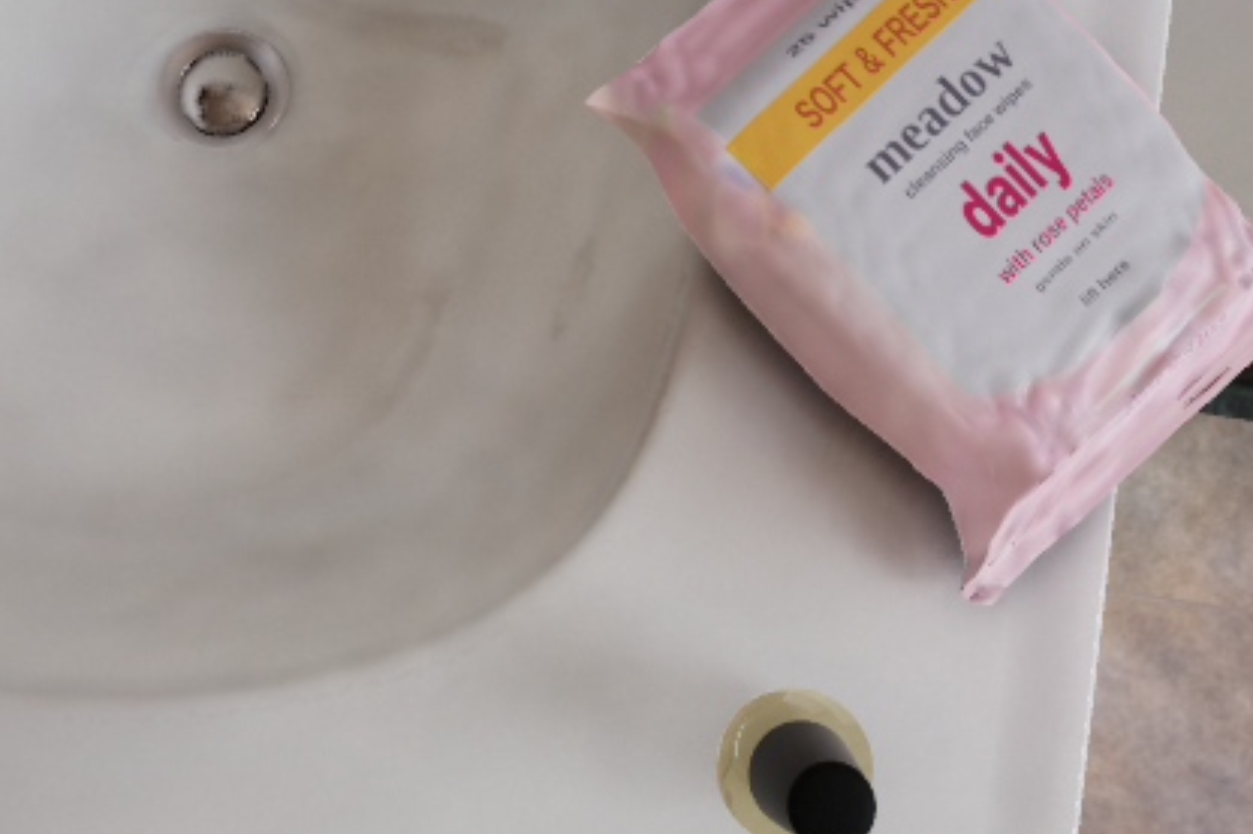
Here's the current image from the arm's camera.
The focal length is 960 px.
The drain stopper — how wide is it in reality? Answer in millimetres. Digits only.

36

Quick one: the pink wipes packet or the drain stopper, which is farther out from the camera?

drain stopper

